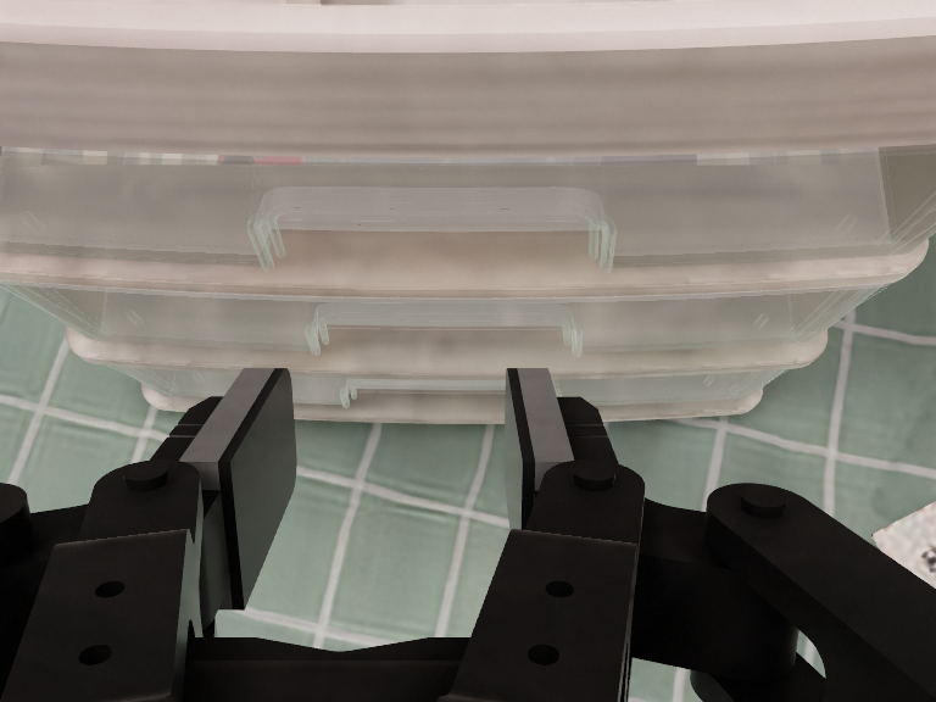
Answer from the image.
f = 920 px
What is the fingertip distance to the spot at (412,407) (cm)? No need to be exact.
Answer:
17 cm
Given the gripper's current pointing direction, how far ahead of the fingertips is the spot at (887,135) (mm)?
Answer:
7 mm
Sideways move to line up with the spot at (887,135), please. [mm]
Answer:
75 mm right
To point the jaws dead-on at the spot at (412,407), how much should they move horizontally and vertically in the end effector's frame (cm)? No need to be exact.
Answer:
1 cm left, 6 cm down
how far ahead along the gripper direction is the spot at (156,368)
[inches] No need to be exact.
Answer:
4 in
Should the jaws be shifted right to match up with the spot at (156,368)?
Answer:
no
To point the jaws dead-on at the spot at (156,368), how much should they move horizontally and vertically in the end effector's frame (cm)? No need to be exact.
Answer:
8 cm left, 3 cm down
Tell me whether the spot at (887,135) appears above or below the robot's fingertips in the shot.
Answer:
above
